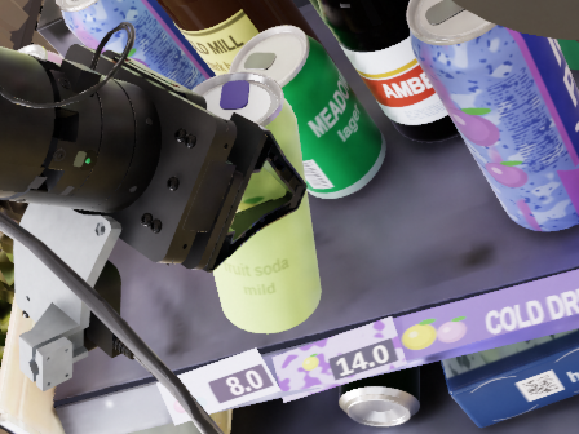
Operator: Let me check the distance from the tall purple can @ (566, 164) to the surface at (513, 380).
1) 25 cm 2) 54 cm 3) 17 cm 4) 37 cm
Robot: 1
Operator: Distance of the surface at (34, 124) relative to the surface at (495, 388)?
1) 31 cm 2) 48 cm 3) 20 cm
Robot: 2
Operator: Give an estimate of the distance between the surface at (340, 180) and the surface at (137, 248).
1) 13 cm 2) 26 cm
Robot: 2
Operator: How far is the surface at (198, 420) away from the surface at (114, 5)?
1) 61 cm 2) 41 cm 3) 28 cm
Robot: 2
